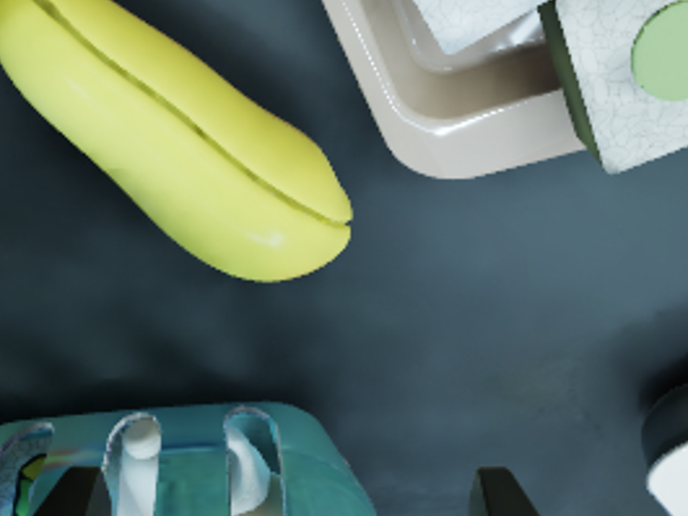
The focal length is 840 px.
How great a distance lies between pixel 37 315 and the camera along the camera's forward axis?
0.222 meters

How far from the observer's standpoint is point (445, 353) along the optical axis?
0.255 meters

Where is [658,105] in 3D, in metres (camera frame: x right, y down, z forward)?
(0.059, -0.028, 0.160)

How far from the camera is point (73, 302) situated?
0.221 metres

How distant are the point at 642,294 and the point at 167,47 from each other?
0.158m

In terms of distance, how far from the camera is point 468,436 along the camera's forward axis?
288 millimetres

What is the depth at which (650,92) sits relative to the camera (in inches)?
6.19

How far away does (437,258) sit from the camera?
227mm

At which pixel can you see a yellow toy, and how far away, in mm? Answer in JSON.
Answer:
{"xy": [159, 149], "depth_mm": 156}

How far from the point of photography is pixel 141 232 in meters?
0.207

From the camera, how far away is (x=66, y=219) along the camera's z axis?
20.2 centimetres

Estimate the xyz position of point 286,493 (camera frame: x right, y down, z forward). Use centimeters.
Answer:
(-1.5, 6.1, 21.5)
